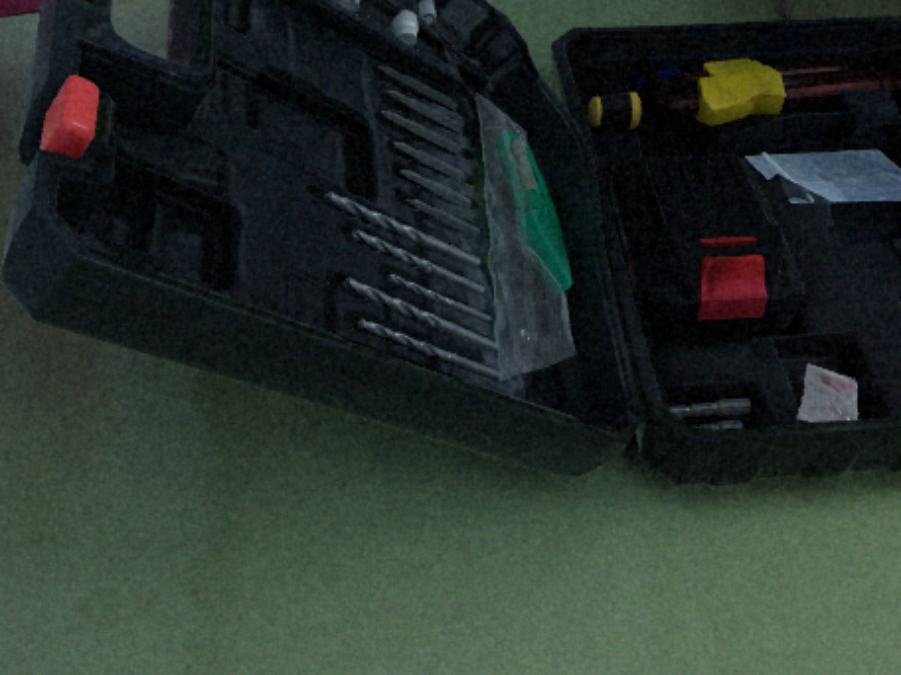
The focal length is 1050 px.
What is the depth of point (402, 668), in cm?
40.3
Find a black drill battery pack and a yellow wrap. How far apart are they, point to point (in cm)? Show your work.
Black drill battery pack: at (672, 216), depth ≈ 48.8 cm
Yellow wrap: at (741, 83), depth ≈ 57.5 cm
Difference across the image ≈ 9.9 cm
Depth difference = 57.5 - 48.8 = 8.7 cm
Distance = √(difference across the image² + depth difference²) = √(9.9² + 8.7²) = 13.2 cm
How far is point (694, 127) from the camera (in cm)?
60.0
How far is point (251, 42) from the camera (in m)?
0.45
